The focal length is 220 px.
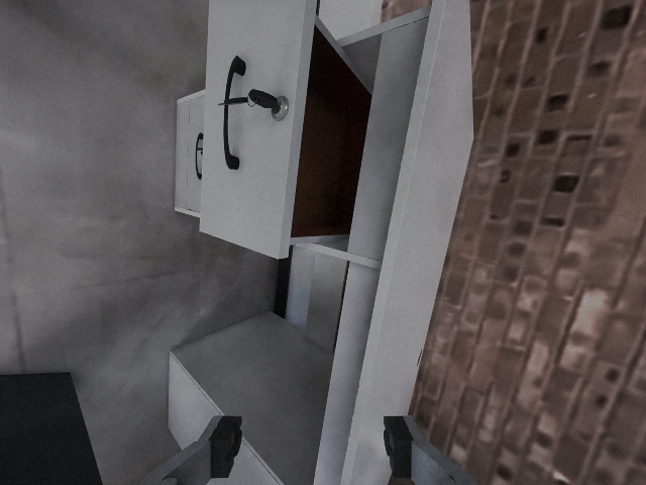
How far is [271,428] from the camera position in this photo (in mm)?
565

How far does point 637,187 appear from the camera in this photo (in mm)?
514

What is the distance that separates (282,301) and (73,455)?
2.588 feet

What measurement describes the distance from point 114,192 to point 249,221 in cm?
58.5

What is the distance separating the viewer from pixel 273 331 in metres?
0.98

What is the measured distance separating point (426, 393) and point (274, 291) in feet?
2.61

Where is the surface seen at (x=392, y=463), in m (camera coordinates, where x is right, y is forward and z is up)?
(0.033, 0.105, -0.107)

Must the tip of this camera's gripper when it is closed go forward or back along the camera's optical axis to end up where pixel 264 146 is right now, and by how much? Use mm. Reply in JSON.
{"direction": "forward", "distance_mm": 110}

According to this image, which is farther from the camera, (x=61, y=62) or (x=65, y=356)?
(x=65, y=356)

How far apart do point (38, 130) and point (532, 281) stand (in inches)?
50.38

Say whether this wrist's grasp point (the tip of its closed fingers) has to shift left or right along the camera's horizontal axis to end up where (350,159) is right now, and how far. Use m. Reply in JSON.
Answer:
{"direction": "right", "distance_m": 0.077}

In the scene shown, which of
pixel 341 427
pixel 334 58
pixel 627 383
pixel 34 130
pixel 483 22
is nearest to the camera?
pixel 334 58

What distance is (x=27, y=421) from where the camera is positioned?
0.42 m

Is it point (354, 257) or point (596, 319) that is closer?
point (354, 257)

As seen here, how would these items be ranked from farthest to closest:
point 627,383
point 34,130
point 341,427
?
point 627,383
point 34,130
point 341,427

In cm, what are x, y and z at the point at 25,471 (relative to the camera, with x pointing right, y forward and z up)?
(-48.3, 35.2, -37.1)

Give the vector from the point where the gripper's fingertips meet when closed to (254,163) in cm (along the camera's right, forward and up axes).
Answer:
(-7.0, 12.1, 19.0)

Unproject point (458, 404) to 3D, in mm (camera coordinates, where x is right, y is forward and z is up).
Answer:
(473, 756, -565)

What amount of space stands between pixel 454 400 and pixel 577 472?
301mm

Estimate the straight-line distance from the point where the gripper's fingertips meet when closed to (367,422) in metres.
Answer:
0.25

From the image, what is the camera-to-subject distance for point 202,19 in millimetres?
657

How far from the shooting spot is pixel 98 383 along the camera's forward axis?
2.091ft

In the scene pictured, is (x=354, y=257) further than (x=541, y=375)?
No

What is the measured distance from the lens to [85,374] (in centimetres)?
60.9

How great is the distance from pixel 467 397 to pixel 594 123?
2.857ft

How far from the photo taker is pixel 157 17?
57.8 centimetres

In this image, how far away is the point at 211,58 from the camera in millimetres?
280
